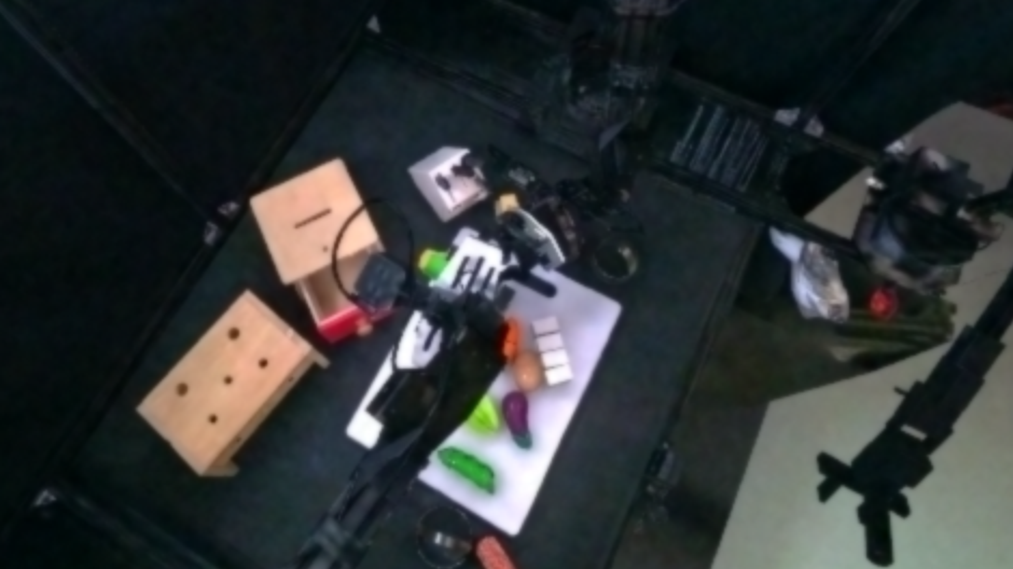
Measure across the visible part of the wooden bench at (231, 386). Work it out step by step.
Physical size ≈ 13.7 cm
Opposite edges: (191, 349), (265, 418)
Apparent size = sqrt((265 - 191)^2 + (418 - 349)^2) = 101 px
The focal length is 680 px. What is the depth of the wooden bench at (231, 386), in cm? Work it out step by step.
Distance from the camera = focal length * physical size / apparent size = 680 * 13.7 / 101 = 92.2 cm
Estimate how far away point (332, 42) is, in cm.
120.0
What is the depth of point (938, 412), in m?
0.725
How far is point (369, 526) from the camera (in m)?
0.537
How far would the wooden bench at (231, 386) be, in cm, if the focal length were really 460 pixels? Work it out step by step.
Distance from the camera = focal length * physical size / apparent size = 460 * 13.7 / 101 = 62.4 cm
